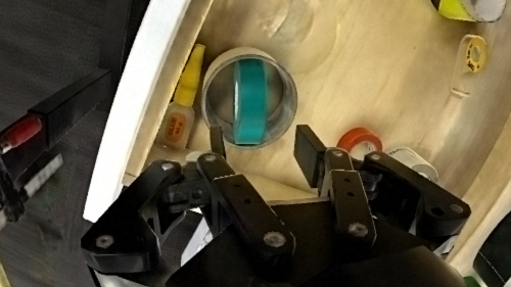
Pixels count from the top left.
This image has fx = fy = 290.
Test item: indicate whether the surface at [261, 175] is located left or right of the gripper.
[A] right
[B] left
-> A
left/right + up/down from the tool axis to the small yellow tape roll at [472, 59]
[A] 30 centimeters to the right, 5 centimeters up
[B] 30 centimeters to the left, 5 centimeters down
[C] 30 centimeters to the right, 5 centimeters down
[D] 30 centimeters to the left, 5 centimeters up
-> A
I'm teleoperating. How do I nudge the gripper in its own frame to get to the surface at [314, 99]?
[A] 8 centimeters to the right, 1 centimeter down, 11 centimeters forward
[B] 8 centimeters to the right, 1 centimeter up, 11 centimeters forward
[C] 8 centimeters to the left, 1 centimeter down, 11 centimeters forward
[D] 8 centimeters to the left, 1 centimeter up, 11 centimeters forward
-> A
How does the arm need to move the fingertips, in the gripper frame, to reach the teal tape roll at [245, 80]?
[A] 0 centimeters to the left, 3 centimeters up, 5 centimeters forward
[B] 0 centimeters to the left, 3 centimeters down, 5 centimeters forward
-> A
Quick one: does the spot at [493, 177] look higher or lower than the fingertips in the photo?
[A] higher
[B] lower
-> B
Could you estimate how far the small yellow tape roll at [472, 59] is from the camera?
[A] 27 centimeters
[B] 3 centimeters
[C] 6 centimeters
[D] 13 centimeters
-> A
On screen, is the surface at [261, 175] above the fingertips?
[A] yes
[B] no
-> B
